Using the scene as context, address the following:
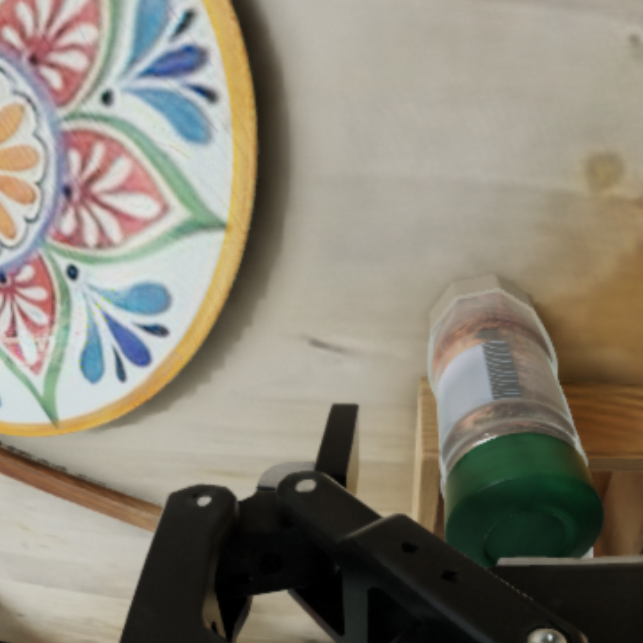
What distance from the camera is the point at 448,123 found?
0.654 feet

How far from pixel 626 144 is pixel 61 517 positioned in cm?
34.7

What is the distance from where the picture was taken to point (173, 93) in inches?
7.53

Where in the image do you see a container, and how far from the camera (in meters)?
(489,377), 0.162 meters

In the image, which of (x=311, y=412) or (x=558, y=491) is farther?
(x=311, y=412)

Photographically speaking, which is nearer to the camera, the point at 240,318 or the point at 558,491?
the point at 558,491

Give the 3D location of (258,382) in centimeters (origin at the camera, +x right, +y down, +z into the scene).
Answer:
(-2.8, 2.6, 26.0)

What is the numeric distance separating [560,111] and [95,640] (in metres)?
0.456

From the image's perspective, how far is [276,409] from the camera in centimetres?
26.6

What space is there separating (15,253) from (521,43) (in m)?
0.214

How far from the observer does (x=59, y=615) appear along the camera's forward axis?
14.98 inches

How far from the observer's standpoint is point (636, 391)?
0.231 metres

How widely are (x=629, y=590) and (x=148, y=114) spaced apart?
20.0 cm

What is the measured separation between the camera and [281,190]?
219 mm

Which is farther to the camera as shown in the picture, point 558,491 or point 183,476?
point 183,476

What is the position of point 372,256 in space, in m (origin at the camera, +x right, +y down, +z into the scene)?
(0.019, -0.025, 0.227)

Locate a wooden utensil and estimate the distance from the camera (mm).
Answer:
(89,496), 292 mm

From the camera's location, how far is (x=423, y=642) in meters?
0.074

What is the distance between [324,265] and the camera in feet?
0.758
